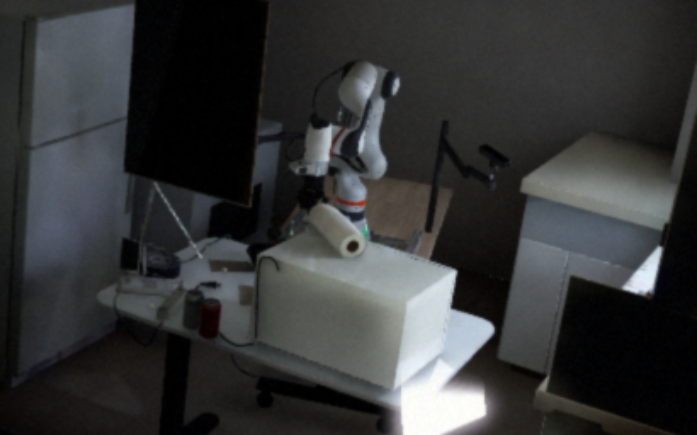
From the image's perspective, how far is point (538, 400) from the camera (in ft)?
11.646

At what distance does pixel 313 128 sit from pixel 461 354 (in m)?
0.912

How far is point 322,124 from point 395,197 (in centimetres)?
140.3

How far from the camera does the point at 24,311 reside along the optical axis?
16.033 feet

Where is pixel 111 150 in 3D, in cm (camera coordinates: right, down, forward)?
(-98.0, -27.8, 512.8)

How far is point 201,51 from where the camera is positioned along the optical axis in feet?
12.202

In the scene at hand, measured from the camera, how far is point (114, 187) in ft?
17.152

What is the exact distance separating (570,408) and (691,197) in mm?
721

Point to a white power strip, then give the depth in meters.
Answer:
[167, 311], 4.079 meters

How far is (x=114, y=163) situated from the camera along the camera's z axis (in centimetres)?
517.8

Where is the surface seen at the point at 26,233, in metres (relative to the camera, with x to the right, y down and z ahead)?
(-1.235, 0.062, 4.760)

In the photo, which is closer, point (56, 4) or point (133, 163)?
point (133, 163)

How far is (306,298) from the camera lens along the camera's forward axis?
152.18 inches

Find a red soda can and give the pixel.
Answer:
(206, 313)

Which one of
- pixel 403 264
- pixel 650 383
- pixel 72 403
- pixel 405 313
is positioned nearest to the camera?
pixel 650 383

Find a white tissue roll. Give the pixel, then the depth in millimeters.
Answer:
(340, 231), 3987 millimeters

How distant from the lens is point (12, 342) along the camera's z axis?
493.2 centimetres

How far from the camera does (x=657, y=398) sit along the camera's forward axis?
3.378 meters

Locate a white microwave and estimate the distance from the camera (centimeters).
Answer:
(325, 318), 385.0 centimeters

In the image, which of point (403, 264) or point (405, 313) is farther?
point (403, 264)

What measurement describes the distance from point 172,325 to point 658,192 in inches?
96.88
